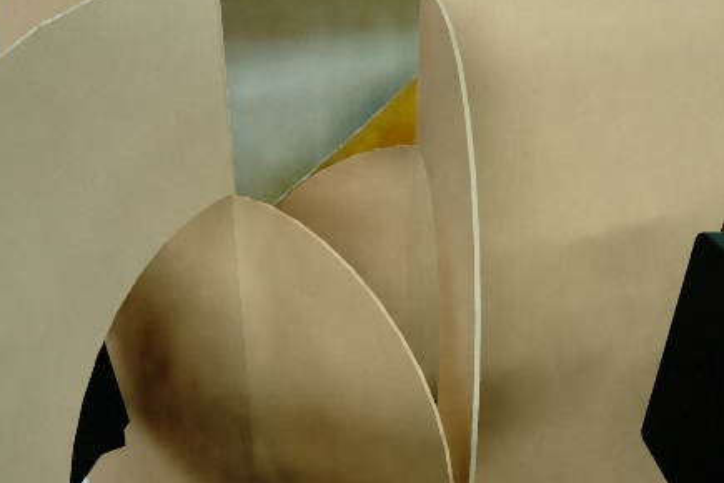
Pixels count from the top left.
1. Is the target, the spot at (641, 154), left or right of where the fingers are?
right
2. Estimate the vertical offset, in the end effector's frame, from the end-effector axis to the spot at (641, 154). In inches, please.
up 0.6
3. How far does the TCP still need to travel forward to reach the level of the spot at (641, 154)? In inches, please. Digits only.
0.7
